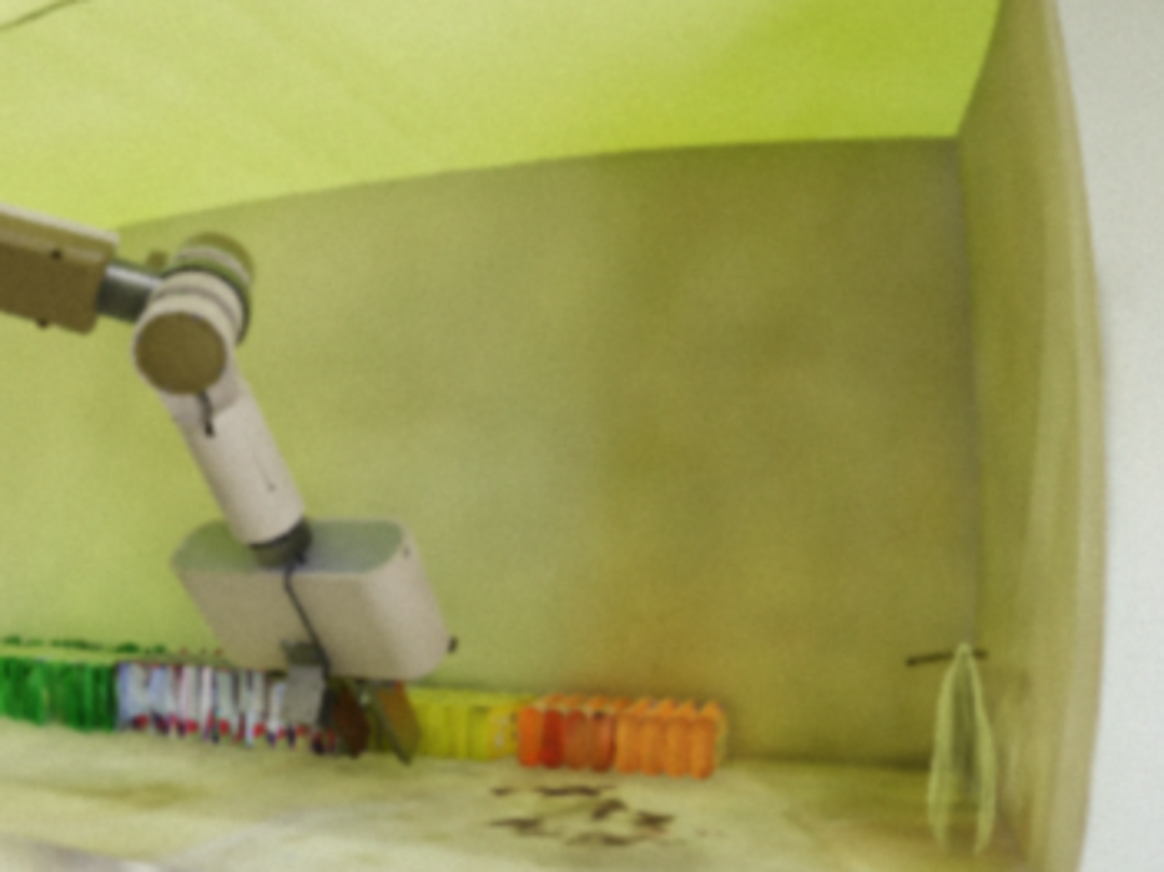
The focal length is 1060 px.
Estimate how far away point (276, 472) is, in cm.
53.9
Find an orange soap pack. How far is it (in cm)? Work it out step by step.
Pixel: (698, 734)
Edge pixels: (617, 735), (726, 740)
Size in pixels = sqrt((726 - 617)**2 + (740 - 735)**2) = 109 px
Physical size ~ 7.0 cm
Distance = focal length * physical size / size in pixels = 1060 * 7.0 / 109 = 68.1 cm
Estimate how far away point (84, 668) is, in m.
0.791
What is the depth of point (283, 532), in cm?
55.4
